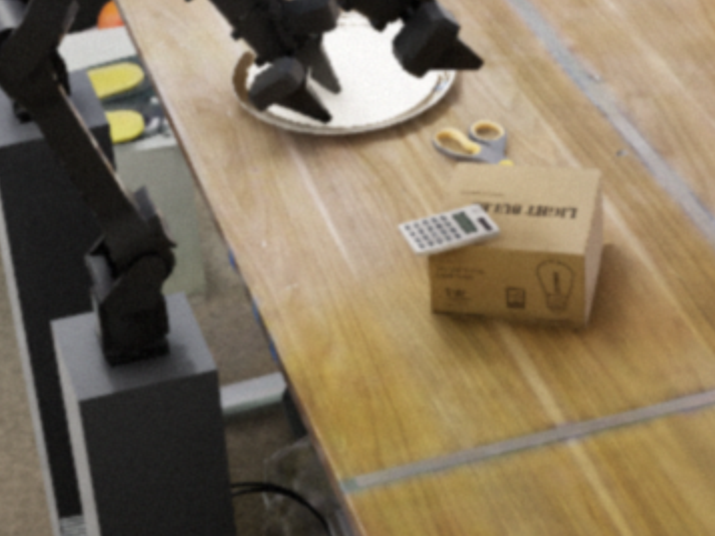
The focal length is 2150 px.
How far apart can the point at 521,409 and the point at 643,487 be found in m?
0.15

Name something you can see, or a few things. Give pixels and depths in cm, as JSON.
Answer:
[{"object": "cardboard packing box", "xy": [561, 205], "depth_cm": 213.6}, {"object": "white calculator", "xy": [439, 231], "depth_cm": 210.1}]

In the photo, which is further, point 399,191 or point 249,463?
point 249,463

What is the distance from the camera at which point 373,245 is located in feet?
7.39

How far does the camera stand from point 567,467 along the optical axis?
1.95m

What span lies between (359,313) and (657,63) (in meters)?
0.58

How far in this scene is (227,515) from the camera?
2.20m

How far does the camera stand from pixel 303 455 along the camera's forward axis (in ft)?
10.57

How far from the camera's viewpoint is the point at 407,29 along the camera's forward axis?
195.8 centimetres

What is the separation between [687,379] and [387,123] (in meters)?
0.55

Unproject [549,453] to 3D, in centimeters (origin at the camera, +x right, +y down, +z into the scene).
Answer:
(17.5, 16.9, 196.2)

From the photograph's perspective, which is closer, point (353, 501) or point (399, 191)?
point (353, 501)

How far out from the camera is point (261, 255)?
7.379 feet

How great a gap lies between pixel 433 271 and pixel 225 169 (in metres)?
0.37

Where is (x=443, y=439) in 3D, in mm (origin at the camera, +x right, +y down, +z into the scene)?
(80, 158, 1986)

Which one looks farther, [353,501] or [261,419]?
[261,419]

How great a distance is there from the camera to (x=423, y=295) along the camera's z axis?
2.17 meters

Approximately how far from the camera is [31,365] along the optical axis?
2640 mm
